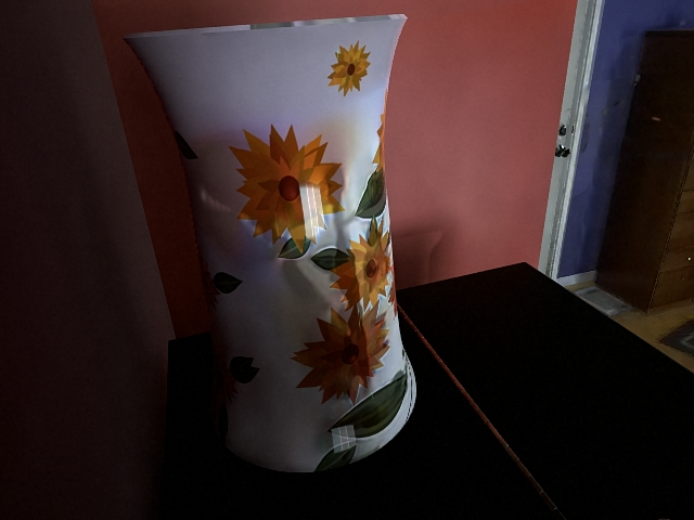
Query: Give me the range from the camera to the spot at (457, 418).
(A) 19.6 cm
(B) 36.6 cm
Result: (B) 36.6 cm
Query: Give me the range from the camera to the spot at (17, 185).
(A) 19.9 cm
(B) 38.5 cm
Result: (A) 19.9 cm
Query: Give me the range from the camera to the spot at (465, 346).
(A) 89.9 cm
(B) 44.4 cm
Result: (B) 44.4 cm
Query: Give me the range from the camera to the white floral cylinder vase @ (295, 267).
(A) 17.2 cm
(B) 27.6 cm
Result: (B) 27.6 cm
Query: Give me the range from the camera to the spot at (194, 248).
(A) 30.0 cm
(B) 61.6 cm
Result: (B) 61.6 cm
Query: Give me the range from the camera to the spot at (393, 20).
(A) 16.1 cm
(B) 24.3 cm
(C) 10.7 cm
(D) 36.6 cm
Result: (B) 24.3 cm
